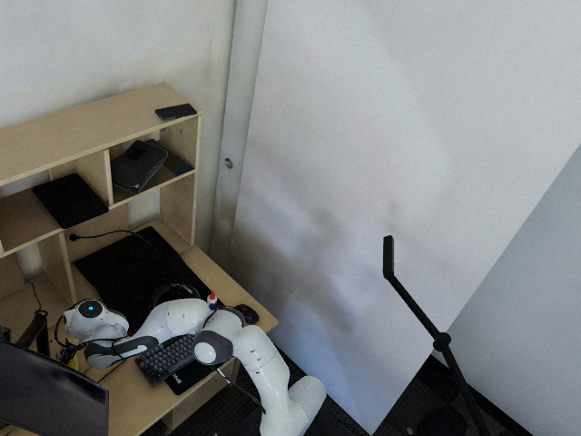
Q1. Work out how much farther the black gooseneck stand at (x=157, y=280) lies from the camera than the surface at (x=1, y=142) does. Answer in feet.
A1. 2.1

Q2. Pick the farther one: the black case at (x=138, y=161) or the surface at (x=1, y=67).
A2. black case at (x=138, y=161)

Q3. The surface at (x=531, y=203) closer than 10 ft to the lens? (yes/no)
A3. Yes.

